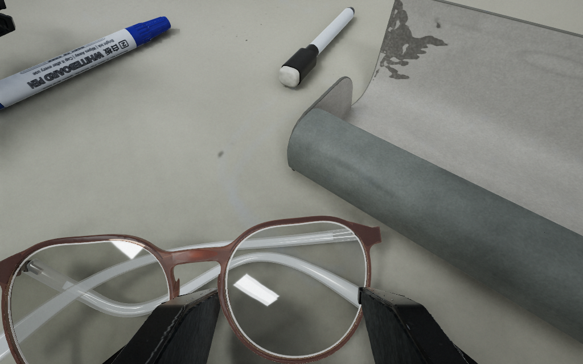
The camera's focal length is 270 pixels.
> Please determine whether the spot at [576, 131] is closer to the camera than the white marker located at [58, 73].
Yes.
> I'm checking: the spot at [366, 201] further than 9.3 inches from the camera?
No.
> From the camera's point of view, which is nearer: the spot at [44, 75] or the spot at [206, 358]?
The spot at [206, 358].
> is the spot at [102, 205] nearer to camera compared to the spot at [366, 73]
Yes.
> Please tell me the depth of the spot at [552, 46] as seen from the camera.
4.4 inches.
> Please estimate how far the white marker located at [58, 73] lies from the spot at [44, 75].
0.3 inches.
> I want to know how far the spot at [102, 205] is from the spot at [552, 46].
8.3 inches.
